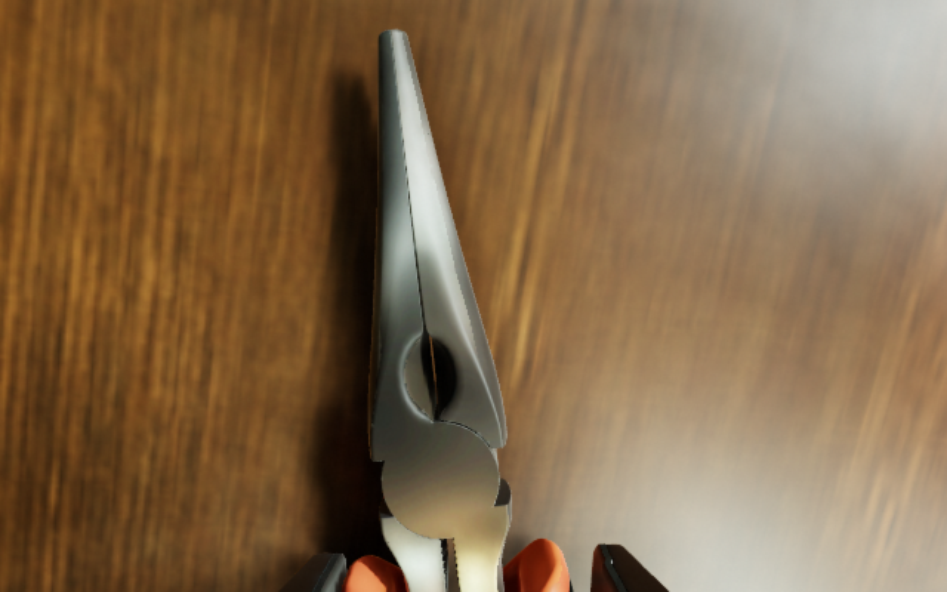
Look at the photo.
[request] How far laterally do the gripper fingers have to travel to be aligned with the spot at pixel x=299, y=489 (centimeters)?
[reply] 2.7 centimetres to the left
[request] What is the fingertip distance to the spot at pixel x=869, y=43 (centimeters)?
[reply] 10.5 centimetres
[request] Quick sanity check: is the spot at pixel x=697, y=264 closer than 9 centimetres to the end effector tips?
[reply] Yes
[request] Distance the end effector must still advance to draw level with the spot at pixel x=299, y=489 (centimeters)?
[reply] 1.1 centimetres
